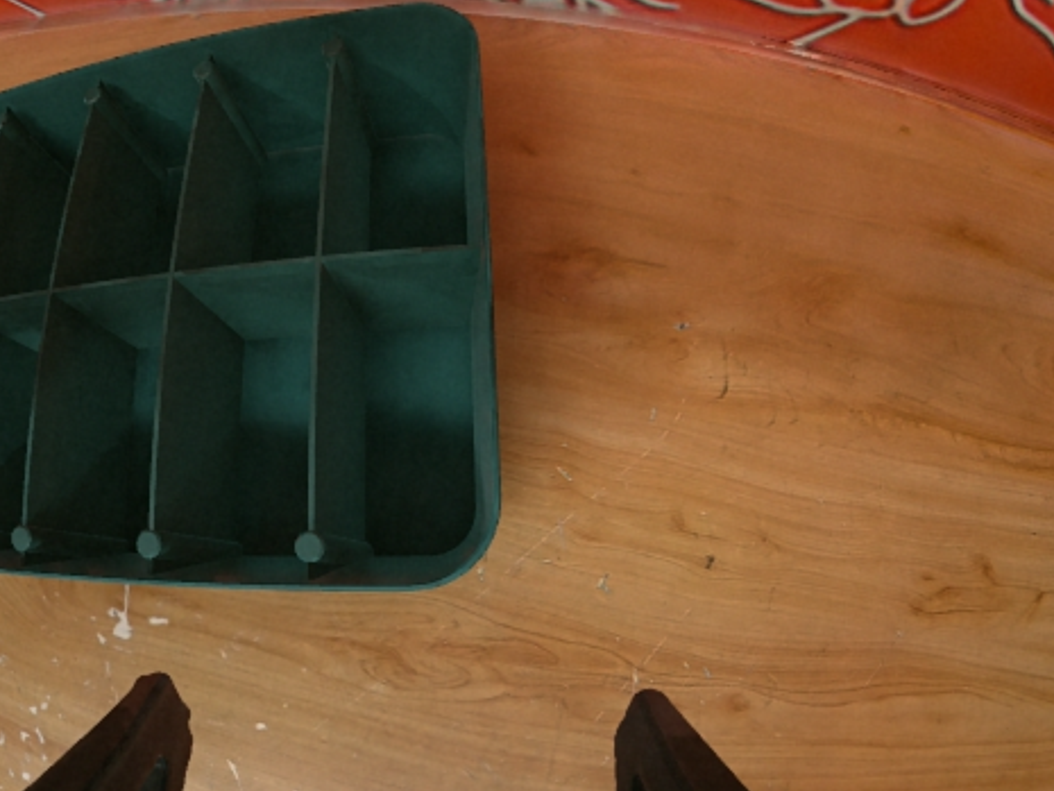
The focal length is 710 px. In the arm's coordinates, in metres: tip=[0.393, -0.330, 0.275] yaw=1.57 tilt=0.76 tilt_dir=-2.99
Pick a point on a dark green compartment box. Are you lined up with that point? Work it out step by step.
Dark green compartment box: pixel (121, 336)
Spot straight below the gripper: (482, 627)
Error right in the picture ≈ -0.173 m
Error up in the picture ≈ 0.123 m
Picture right, in the arm's axes = (cos(yaw), sin(yaw)) = (cos(1.57), sin(1.57)) = (0.001, 1.000)
Picture up, in the arm's axes = (-sin(yaw), cos(yaw)) = (-1.000, 0.001)
Move = error right × picture right + error up × picture up = -0.173 × (0.001, 1.000) + 0.123 × (-1.000, 0.001) = (-0.123, -0.173) m
New position = tip + move = (0.393, -0.330) + (-0.123, -0.173) = (0.270, -0.503) m
Distance to move = √((-0.123)² + (-0.173)²) = 0.212 m
Lined up (within 0.02 m)? 0.212 ≥ 0.02, so no
